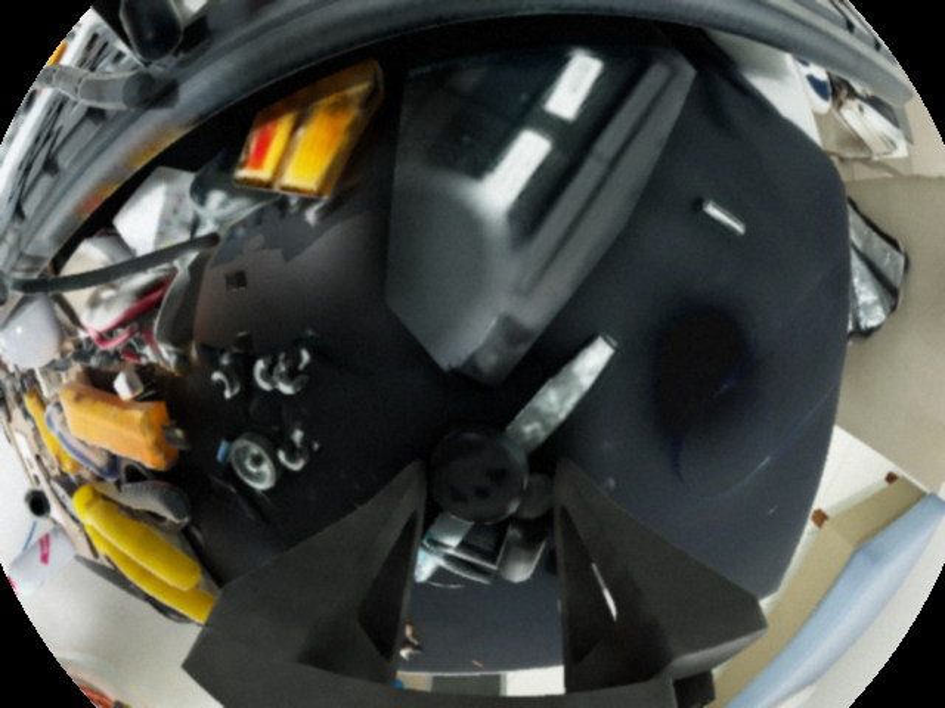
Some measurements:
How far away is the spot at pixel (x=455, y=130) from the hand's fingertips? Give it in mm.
101 mm
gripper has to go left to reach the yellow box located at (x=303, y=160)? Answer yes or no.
Yes
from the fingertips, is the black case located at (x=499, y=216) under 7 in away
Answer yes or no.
Yes
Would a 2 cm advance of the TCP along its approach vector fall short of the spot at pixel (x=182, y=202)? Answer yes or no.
No
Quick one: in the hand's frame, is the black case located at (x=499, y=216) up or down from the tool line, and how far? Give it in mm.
Up by 77 mm
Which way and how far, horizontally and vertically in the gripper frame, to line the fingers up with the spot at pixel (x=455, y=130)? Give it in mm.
Left by 11 mm, then up by 100 mm
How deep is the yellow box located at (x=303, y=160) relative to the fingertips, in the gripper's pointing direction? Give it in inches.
0.5 in
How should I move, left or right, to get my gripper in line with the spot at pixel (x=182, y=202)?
Left
